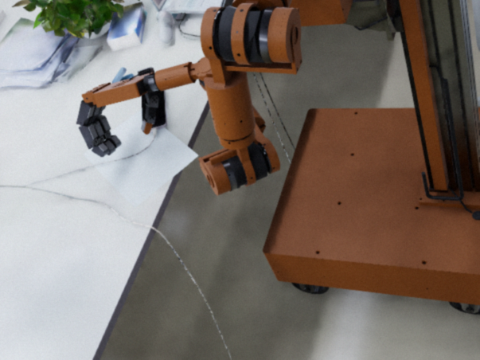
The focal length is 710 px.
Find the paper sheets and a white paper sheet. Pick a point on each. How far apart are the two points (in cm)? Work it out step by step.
Paper sheets: at (65, 47), depth ≈ 233.7 cm
White paper sheet: at (170, 159), depth ≈ 183.6 cm
Offset in the image plane ≈ 51.1 cm
Depth offset = 233.7 - 183.6 = 50.1 cm
Total distance = sqrt(offset in the image plane^2 + depth offset^2) = sqrt(51.1^2 + 50.1^2) = 71.6 cm
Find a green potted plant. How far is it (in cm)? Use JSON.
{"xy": [94, 6], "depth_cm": 214.7}
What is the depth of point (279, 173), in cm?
268.3
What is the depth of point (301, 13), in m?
1.508
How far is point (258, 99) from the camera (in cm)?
299.2
